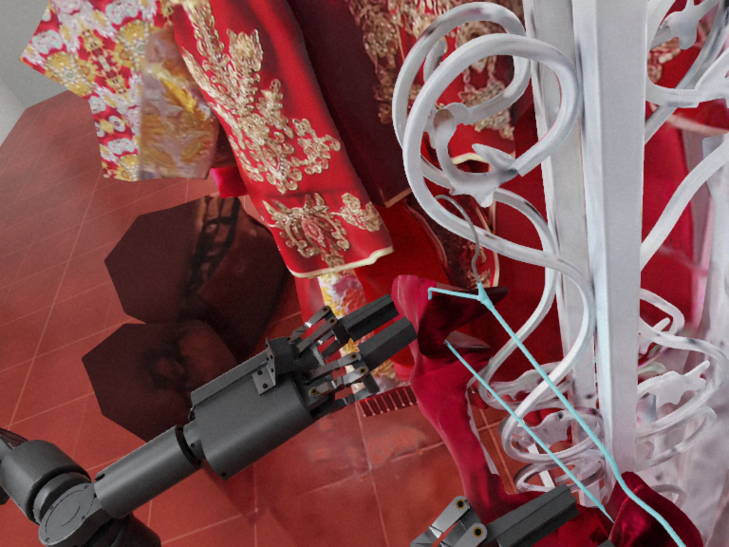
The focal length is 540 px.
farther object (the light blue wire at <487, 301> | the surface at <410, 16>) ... surface at <410, 16>
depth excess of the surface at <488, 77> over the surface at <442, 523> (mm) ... 152
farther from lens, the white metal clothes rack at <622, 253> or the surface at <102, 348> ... surface at <102, 348>
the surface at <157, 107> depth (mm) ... 598
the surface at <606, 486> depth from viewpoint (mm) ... 666
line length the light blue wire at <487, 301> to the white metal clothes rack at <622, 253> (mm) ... 95
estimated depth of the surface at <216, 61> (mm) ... 517
